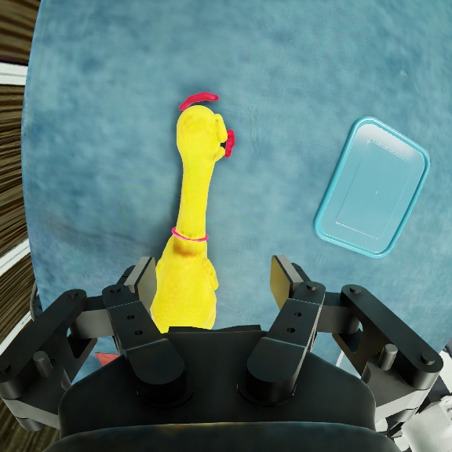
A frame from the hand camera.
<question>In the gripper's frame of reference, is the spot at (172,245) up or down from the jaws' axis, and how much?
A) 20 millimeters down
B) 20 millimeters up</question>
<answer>A</answer>
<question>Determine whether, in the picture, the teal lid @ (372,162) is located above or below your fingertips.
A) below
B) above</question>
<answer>B</answer>
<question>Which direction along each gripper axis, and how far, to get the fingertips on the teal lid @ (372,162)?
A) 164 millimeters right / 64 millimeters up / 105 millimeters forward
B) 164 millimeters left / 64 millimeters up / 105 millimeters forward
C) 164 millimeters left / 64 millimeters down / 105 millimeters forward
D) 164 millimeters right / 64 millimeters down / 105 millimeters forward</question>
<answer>A</answer>
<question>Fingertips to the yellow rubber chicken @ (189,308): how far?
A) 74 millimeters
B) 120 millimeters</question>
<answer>B</answer>
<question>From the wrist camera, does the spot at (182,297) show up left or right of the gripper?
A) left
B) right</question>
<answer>A</answer>
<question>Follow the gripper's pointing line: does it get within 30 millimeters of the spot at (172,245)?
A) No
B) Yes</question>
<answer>A</answer>
